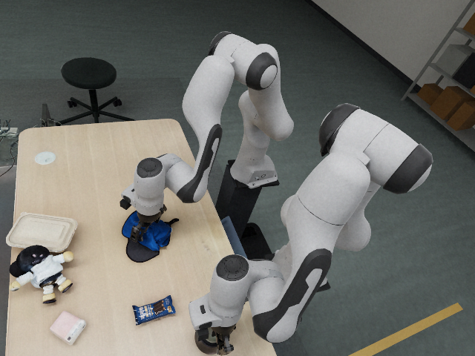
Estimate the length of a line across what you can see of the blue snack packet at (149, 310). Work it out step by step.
Real size ≈ 11.3 cm
Edge pixels: (134, 315), (172, 304)
Size in the image = √((172 - 134)² + (315 - 304)²) = 40 px
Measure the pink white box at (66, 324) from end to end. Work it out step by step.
Real size ≈ 7.6 cm
Edge pixels: (57, 318), (79, 334)
Size in the image = √((79 - 57)² + (334 - 318)²) = 27 px
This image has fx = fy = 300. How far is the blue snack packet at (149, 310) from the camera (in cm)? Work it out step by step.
Depth = focal length · real size / size in the image = 300 · 11.3 / 40 = 84.8 cm
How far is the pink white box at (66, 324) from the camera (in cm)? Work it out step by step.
Depth = focal length · real size / size in the image = 300 · 7.6 / 27 = 84.4 cm
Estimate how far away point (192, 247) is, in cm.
110.5
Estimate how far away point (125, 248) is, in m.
1.049
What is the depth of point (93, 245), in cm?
103.2
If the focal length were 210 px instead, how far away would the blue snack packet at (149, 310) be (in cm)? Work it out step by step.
Depth = focal length · real size / size in the image = 210 · 11.3 / 40 = 59.3 cm
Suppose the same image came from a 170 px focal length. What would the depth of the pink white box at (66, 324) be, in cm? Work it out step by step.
Depth = focal length · real size / size in the image = 170 · 7.6 / 27 = 47.9 cm
